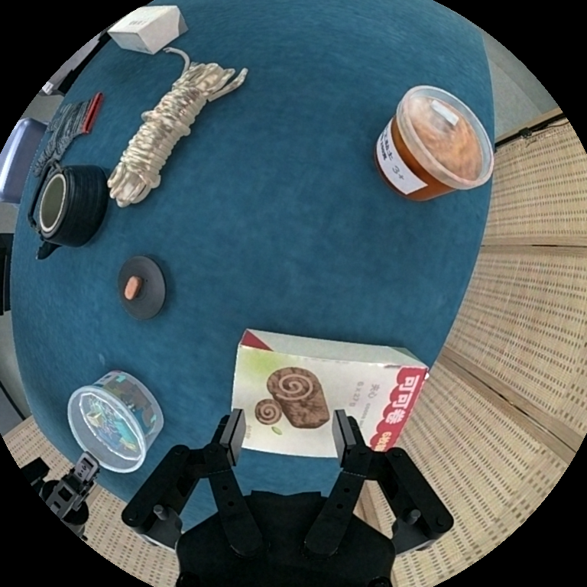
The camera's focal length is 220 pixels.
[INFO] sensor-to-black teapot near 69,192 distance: 11.4 cm
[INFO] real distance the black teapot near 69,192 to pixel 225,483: 24.9 cm
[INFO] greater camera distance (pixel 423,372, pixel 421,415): pixel 421,415
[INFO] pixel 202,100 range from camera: 13.9 cm
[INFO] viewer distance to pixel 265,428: 15.7 cm
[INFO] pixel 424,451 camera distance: 42.4 cm
